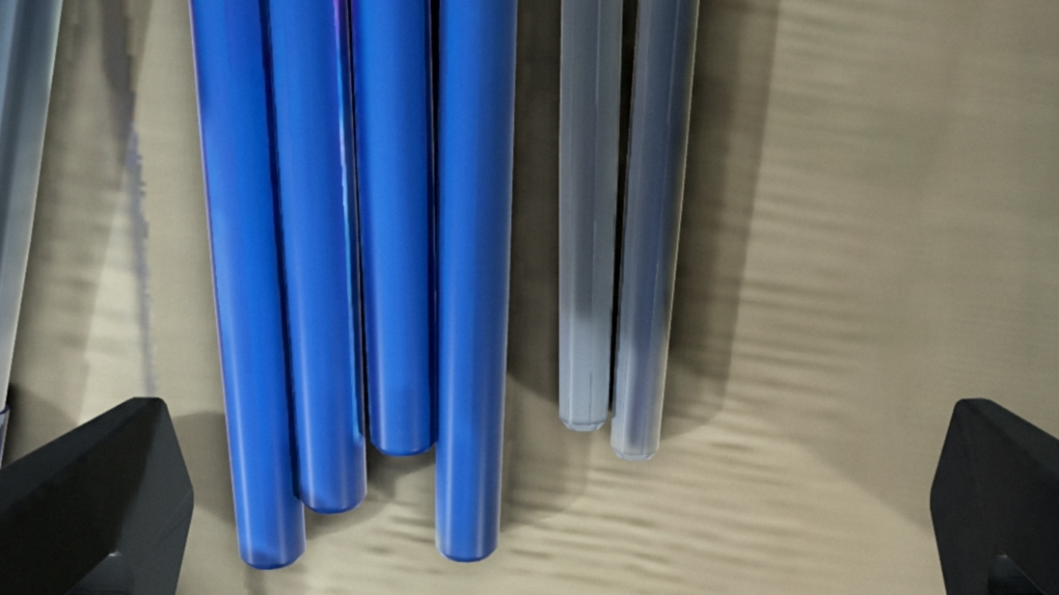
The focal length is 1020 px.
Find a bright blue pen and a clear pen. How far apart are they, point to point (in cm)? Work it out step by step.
Bright blue pen: pixel (377, 33), depth ≈ 14.9 cm
Clear pen: pixel (650, 252), depth ≈ 15.9 cm
Gap in the image plane ≈ 5.1 cm
Depth gap = 15.9 - 14.9 = 1.0 cm
Total distance = √(gap in the image plane² + depth gap²) = √(5.1² + 1.0²) = 5.2 cm
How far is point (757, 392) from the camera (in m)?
0.174
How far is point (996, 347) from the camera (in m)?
0.173
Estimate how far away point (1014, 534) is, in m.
0.084
